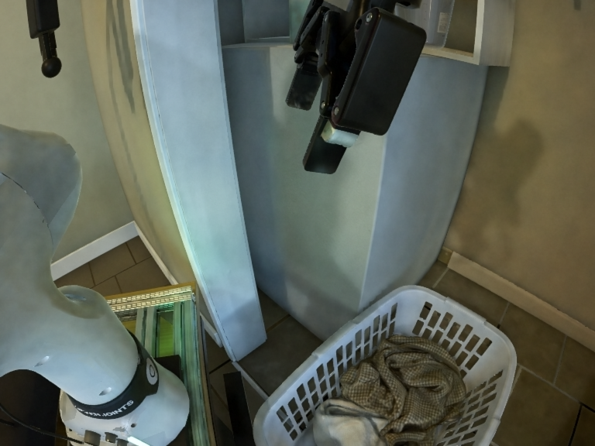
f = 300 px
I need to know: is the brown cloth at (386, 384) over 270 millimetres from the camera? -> Yep.
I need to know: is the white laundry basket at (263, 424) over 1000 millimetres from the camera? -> Nope.
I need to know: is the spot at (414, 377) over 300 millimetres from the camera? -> Yep.
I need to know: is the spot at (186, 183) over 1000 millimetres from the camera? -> Nope.
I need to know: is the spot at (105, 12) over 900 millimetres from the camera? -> Nope.
